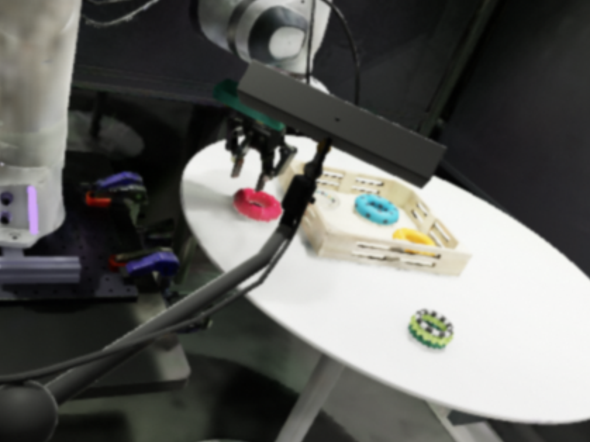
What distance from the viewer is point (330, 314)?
90.4cm

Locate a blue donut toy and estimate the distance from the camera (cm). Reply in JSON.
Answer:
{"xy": [382, 207], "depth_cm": 128.4}

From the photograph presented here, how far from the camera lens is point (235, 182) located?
3.904 feet

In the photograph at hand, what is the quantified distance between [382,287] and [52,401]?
2.601ft

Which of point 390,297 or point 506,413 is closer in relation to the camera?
point 506,413

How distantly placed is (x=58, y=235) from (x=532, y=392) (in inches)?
29.57

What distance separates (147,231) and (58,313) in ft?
1.150

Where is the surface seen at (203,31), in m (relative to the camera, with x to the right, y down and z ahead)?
(-0.145, -0.296, 0.933)

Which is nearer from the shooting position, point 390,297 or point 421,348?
point 421,348

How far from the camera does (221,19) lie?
889 mm

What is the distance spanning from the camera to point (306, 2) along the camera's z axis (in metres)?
0.909

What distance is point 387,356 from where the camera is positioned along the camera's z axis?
86.4cm

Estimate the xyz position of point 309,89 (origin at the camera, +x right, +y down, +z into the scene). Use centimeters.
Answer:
(1.0, -10.8, 49.9)

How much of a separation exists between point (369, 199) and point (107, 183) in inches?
22.04

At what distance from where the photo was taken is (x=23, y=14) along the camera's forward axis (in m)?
0.580

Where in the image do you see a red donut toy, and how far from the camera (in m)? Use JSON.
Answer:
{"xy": [269, 214], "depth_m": 1.071}

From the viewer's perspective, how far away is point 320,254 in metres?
1.039

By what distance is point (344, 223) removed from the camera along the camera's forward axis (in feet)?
3.909

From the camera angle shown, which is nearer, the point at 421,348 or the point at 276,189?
the point at 421,348
